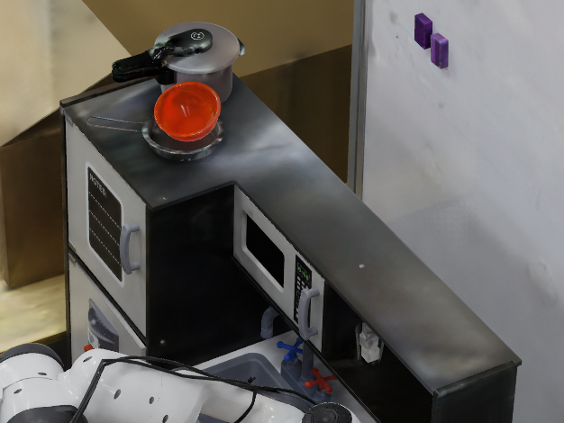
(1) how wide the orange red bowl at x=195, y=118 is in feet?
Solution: approx. 0.3 ft
